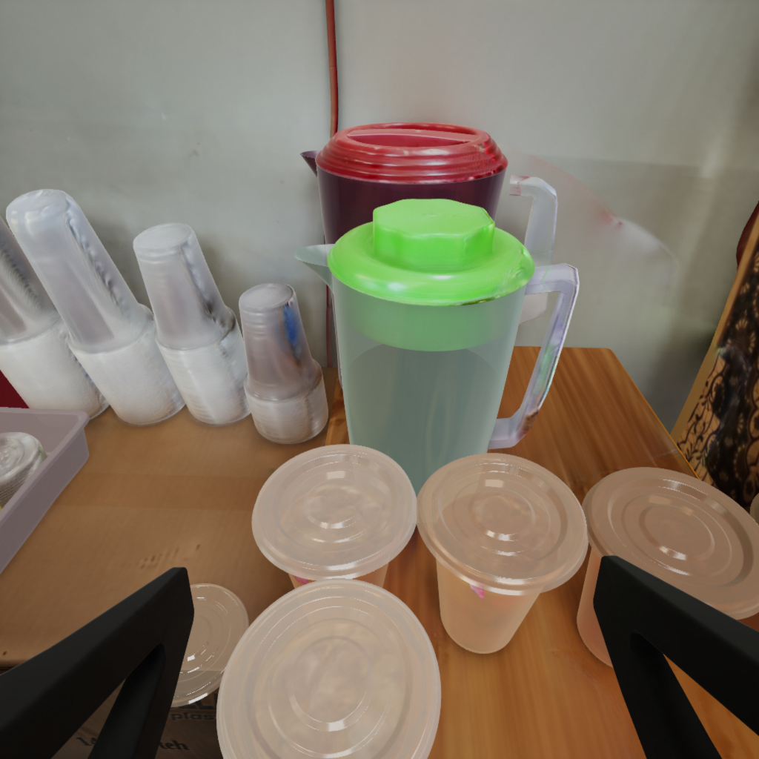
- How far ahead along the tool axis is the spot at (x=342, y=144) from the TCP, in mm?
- 359 millimeters.
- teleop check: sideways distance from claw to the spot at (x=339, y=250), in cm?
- 2.6 centimeters to the left.
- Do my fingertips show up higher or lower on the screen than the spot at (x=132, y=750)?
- Higher.
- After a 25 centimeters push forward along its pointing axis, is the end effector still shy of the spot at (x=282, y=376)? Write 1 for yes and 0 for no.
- 1
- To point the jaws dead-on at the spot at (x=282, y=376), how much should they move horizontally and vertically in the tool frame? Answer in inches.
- 4.0 inches to the left, 4.2 inches down.
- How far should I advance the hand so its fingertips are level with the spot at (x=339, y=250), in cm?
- 24.2 centimeters.
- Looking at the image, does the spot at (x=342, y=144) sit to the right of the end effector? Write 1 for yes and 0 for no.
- 0
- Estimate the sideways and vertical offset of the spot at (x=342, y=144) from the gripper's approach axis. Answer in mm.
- 29 millimeters to the left, 117 millimeters up.
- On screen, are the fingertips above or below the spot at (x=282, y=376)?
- Below.
